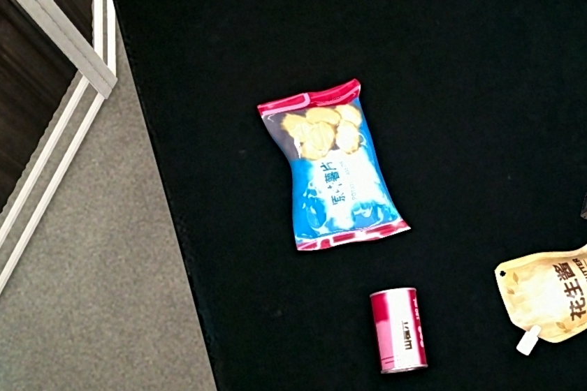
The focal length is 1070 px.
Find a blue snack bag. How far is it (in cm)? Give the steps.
Position in the image: (326, 154)
Edges: (312, 92), (354, 241)
Span in the image = √((354 − 312)² + (241 − 92)²) = 155 px
Actual span ≈ 19.0 cm
Distance from the camera = focal length × actual span / span in the image = 1070 × 19.0 / 155 = 131.2 cm
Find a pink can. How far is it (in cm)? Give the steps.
Position in the image: (401, 326)
Edges: (392, 289), (404, 371)
Span in the image = √((404 − 392)² + (371 − 289)²) = 83 px
Actual span ≈ 9.8 cm
Distance from the camera = focal length × actual span / span in the image = 1070 × 9.8 / 83 = 126.3 cm
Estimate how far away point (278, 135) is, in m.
1.27
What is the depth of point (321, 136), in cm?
124.9
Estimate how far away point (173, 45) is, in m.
1.33
